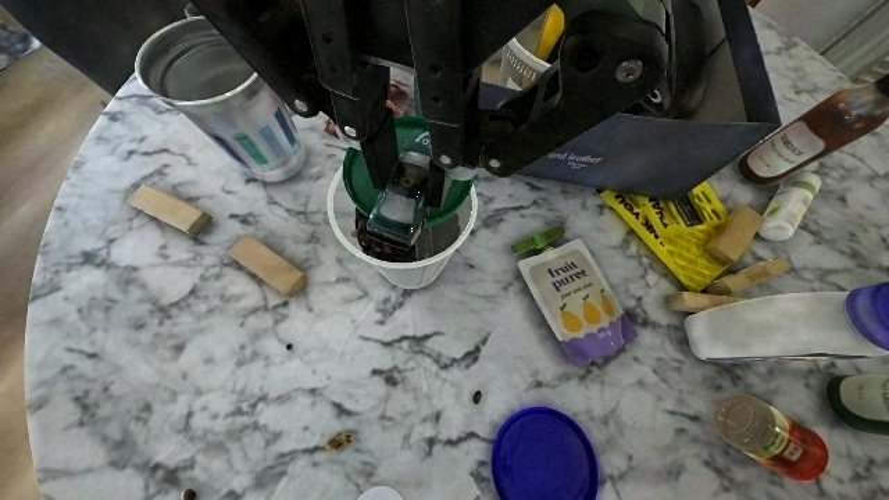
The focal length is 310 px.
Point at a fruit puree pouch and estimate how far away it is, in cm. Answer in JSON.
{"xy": [564, 275], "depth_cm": 29.6}
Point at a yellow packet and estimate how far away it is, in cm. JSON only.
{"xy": [709, 217], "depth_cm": 35.2}
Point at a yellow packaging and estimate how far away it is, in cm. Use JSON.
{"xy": [643, 225], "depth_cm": 33.9}
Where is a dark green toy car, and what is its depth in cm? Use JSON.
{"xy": [402, 225], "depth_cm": 14.6}
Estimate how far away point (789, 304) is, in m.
0.21
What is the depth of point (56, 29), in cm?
56.2
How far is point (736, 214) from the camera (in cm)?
33.8
